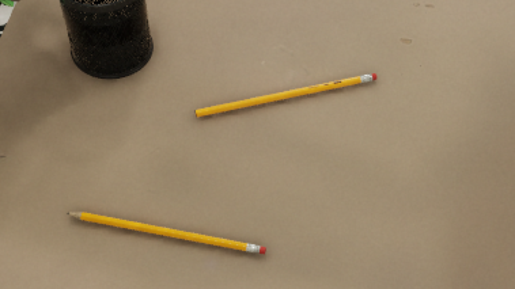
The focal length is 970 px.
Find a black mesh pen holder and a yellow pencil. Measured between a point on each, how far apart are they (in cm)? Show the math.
Black mesh pen holder: at (125, 44), depth ≈ 92.9 cm
Yellow pencil: at (348, 80), depth ≈ 96.6 cm
Gap across the image ≈ 21.7 cm
Depth gap = 96.6 - 92.9 = 3.7 cm
Straight-line distance = √(gap across the image² + depth gap²) = √(21.7² + 3.7²) = 22.0 cm
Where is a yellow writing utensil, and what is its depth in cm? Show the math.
Position in the image: (238, 247)
Edges: (66, 213), (266, 250)
Apparent size = √((266 - 66)² + (250 - 213)²) = 203 px
Real size ≈ 18.3 cm
Depth = focal length × real size / apparent size = 970 × 18.3 / 203 = 87.4 cm
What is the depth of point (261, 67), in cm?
97.9
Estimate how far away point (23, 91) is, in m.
0.947
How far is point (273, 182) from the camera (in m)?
0.905
